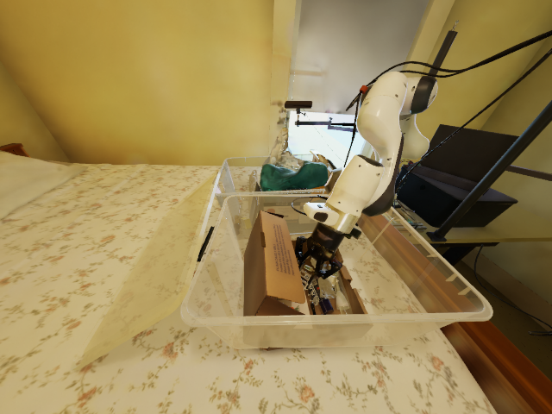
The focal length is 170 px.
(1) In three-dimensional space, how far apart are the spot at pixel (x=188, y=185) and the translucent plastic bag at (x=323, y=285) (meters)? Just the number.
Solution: 0.997
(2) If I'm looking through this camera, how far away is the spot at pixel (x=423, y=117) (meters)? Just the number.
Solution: 1.463
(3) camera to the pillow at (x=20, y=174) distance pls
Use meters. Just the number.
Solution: 0.840
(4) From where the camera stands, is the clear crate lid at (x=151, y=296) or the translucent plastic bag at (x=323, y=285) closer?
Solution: clear crate lid
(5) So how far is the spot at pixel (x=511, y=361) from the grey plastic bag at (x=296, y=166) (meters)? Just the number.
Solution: 0.892
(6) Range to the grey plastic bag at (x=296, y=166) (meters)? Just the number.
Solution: 0.910
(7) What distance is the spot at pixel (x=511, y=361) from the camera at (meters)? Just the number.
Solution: 0.374
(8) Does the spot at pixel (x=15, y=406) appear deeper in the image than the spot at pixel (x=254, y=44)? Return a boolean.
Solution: False
